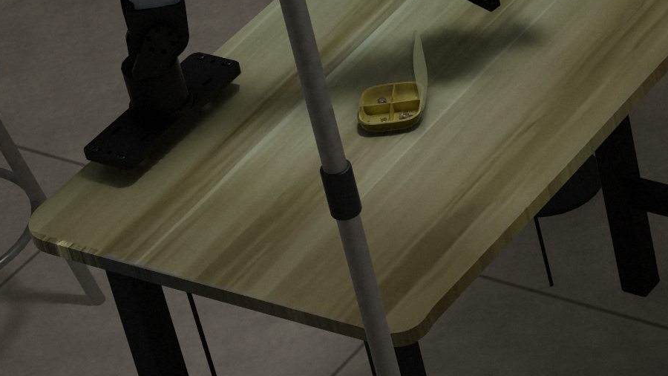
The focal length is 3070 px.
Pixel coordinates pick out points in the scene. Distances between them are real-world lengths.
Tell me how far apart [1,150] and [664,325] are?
93.7 centimetres

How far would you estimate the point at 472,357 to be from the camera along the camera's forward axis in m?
4.118

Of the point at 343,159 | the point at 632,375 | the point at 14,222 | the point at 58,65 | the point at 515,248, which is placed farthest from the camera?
the point at 58,65

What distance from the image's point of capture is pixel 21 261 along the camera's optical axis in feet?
14.851

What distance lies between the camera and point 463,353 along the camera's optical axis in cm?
413.0

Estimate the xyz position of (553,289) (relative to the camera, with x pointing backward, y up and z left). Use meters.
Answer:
(-4.202, -0.138, -0.300)

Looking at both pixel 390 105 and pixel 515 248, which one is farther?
pixel 515 248

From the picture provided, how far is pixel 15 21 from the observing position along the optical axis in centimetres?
509.9

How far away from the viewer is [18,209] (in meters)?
4.641

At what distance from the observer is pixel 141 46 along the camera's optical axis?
3.237 metres

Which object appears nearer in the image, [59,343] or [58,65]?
[59,343]

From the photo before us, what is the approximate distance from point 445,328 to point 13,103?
1021 millimetres

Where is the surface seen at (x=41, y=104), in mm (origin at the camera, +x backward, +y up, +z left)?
(-4870, 132, 463)

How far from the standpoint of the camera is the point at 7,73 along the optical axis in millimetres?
4970

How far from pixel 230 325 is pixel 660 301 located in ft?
1.985

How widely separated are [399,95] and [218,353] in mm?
1030

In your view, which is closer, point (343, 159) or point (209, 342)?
point (343, 159)

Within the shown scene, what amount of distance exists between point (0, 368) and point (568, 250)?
0.814 metres

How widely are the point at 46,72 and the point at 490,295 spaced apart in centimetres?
104.7

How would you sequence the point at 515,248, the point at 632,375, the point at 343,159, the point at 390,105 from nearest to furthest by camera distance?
the point at 343,159, the point at 390,105, the point at 632,375, the point at 515,248

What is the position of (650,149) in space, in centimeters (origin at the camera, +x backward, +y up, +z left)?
(-442.1, 5.5, -45.5)

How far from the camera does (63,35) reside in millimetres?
5030

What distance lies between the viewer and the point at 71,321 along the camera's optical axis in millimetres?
4378
